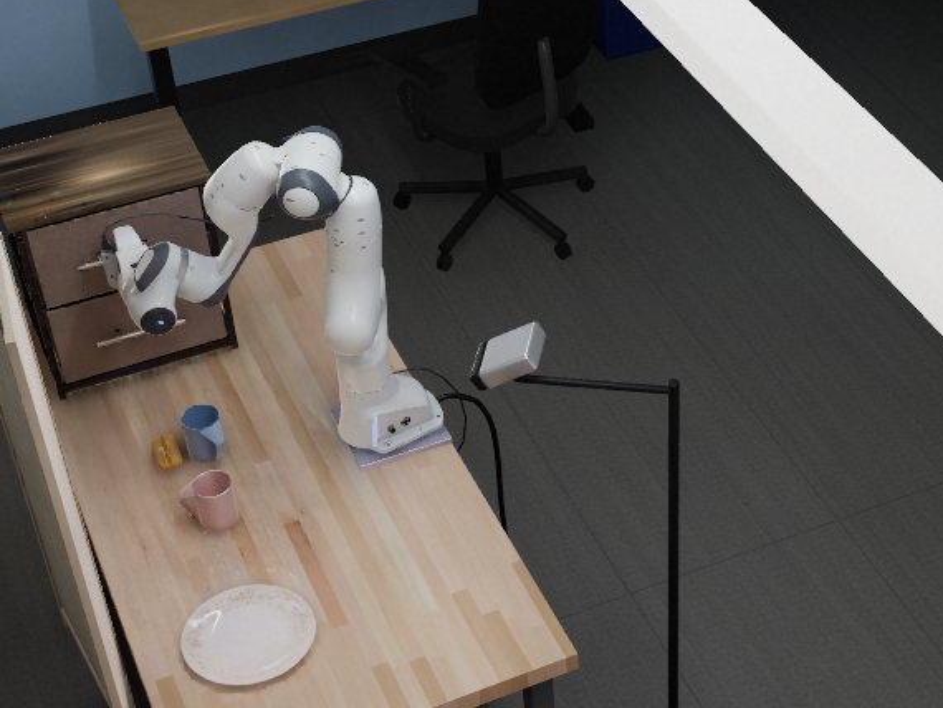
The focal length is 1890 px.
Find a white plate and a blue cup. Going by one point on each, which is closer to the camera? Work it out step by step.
White plate: at (225, 641), depth ≈ 361.0 cm
Blue cup: at (209, 424), depth ≈ 402.2 cm
Depths: 361.0 < 402.2
Closer to the camera: white plate
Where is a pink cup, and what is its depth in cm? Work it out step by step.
Pixel: (224, 510)
Edge pixels: (194, 479), (236, 521)
Size in the image = √((236 − 194)² + (521 − 479)²) = 59 px
Actual size ≈ 12.0 cm
Depth = focal length × actual size ÷ size in the image = 1890 × 12.0 ÷ 59 = 384.4 cm
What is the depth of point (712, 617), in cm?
468.2
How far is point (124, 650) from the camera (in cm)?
462.3
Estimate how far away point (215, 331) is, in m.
4.23
